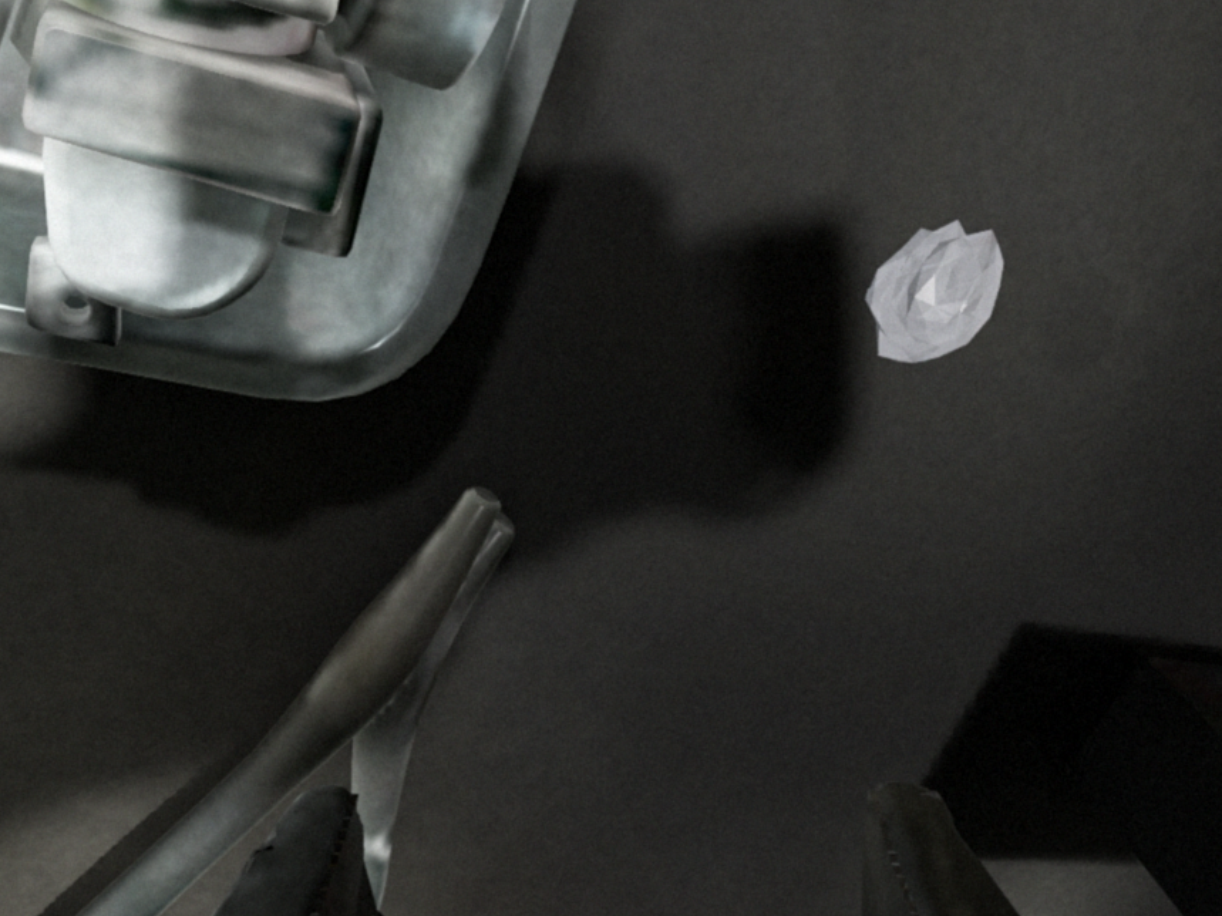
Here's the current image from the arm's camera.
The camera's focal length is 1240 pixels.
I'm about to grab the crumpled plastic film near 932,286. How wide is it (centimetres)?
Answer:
2.9 centimetres.
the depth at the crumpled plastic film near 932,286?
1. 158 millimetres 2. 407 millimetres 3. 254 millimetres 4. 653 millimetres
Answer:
3
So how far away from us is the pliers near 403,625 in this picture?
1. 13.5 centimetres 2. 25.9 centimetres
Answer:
2
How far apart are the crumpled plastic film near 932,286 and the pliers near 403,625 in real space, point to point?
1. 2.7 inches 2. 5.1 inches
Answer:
2
